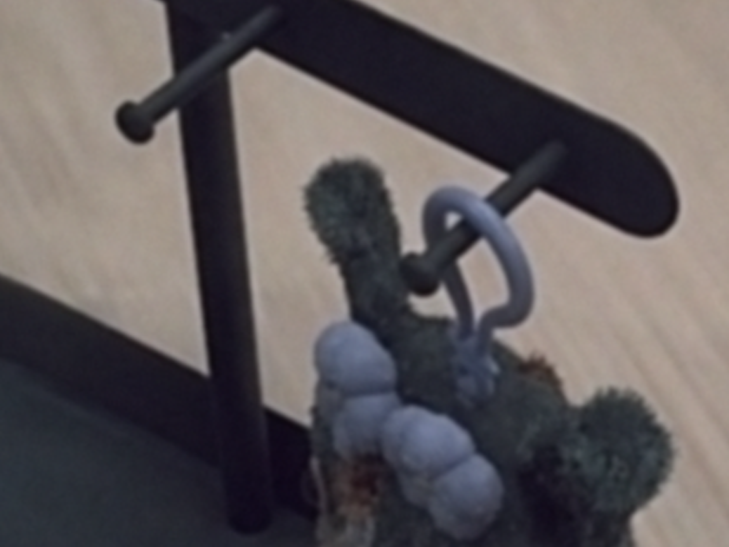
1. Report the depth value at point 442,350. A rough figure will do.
about 54 centimetres
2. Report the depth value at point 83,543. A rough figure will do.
about 69 centimetres
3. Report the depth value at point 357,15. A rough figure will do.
about 53 centimetres
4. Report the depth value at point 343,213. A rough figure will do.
about 54 centimetres
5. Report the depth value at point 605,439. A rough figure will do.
about 49 centimetres
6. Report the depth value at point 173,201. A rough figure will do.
about 77 centimetres
